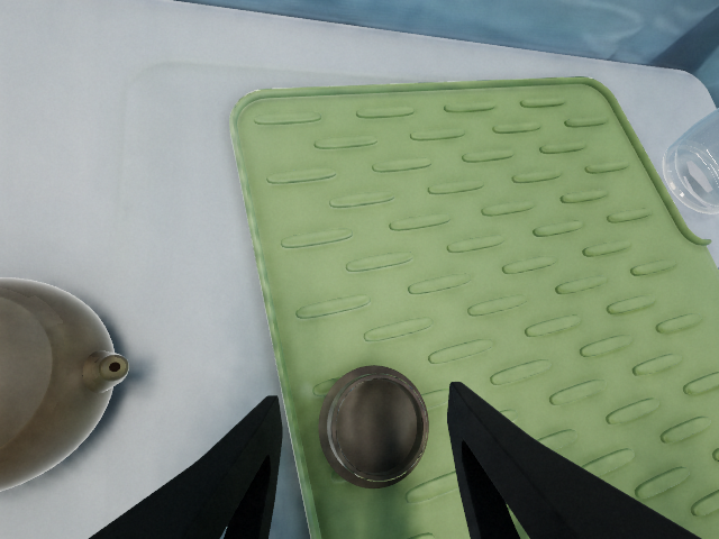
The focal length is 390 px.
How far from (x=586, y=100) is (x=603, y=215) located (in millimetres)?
102

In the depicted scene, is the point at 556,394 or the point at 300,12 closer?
the point at 556,394

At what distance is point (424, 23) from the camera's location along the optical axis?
0.977 ft

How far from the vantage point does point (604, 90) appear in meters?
0.31

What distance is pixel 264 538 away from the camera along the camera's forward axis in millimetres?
90

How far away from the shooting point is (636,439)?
0.752 ft

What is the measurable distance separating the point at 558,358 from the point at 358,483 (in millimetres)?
141

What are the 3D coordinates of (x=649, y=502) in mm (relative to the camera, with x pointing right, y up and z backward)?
(164, -131, -219)

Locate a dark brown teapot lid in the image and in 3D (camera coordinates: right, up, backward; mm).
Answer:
[358,441], at (0, -79, -178)

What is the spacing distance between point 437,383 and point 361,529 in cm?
7.8

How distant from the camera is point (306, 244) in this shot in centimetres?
21.5

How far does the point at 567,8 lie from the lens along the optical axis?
0.29 m

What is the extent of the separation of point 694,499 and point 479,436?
246mm

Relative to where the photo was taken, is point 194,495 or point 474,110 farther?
point 474,110

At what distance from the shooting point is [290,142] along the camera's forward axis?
0.23m

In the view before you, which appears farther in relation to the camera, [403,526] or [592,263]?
[592,263]

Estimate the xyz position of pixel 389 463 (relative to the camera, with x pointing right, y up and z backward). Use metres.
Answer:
(0.014, -0.088, -0.177)

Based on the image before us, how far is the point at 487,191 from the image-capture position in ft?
0.85
